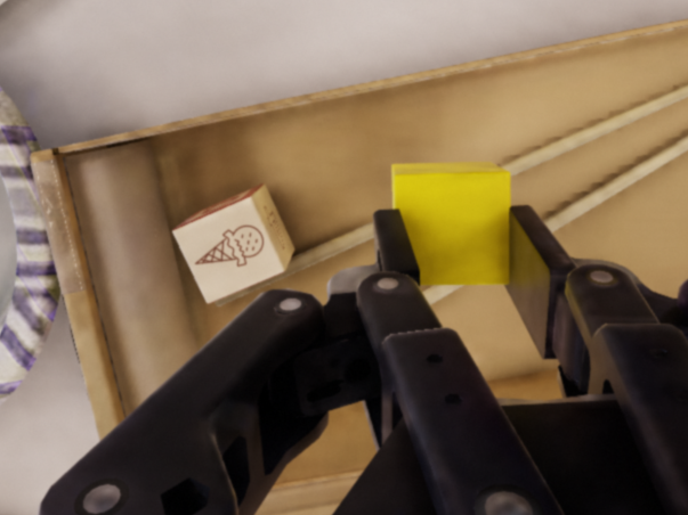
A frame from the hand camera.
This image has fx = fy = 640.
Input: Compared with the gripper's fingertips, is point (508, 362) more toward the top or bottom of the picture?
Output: Bottom.
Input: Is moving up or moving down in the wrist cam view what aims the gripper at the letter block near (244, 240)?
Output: Down.
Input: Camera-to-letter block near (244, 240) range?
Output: About 20.5 cm.
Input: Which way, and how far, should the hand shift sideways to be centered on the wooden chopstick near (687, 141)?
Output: Right 9.2 cm.
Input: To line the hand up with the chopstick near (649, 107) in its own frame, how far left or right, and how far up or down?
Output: Right 8.0 cm / up 1.9 cm.
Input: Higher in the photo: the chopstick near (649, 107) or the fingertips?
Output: The chopstick near (649, 107).
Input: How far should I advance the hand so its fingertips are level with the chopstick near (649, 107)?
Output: About 6.4 cm.
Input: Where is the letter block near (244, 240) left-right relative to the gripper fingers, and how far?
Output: Left 5.8 cm.
